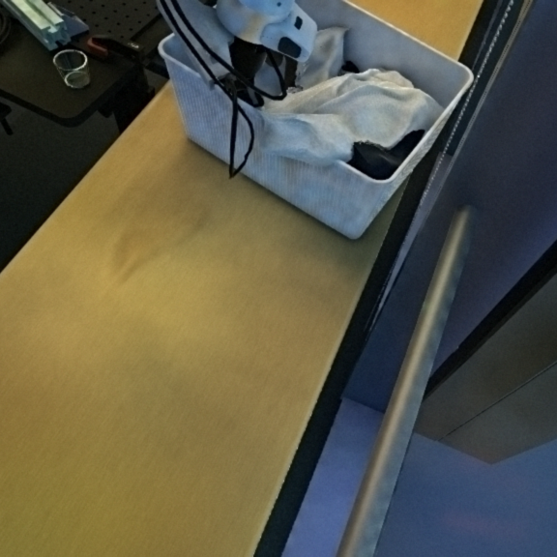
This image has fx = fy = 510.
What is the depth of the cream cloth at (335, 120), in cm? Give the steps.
True size ≈ 24.9 cm
Edges: (259, 143), (427, 94)
Size in pixels = √((427 − 259)² + (143 − 94)²) = 175 px
Distance from the camera = focal length × true size ÷ size in pixels = 510 × 24.9 ÷ 175 = 72.6 cm
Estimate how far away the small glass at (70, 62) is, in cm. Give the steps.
True size ≈ 5.9 cm
Edges: (68, 49), (75, 87)
Size in pixels = √((75 − 68)² + (87 − 49)²) = 39 px
Distance from the camera = focal length × true size ÷ size in pixels = 510 × 5.9 ÷ 39 = 77.2 cm
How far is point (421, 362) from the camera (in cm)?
51.7
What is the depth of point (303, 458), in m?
1.34
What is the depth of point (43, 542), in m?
0.54
